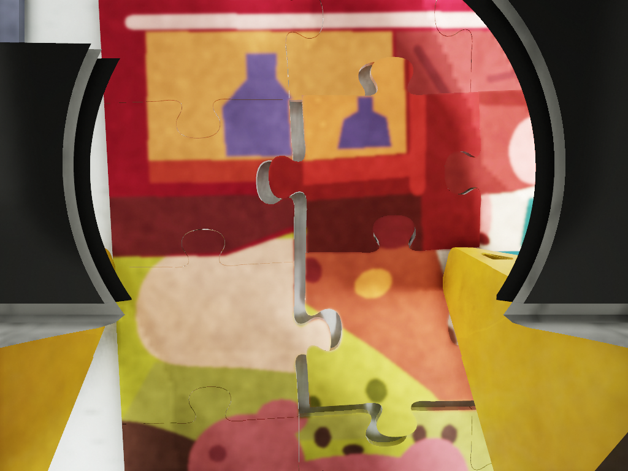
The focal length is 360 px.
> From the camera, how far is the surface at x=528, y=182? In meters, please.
I'd estimate 0.105m.
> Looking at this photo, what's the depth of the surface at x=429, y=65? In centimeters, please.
It's roughly 10.3cm from the lens.
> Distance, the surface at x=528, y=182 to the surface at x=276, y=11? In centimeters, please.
It comes to 8.7cm.
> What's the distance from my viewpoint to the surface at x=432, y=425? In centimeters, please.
10.8cm from the camera.
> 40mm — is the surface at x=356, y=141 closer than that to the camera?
Nope.
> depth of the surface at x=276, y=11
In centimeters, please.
I'd say 10.1cm.
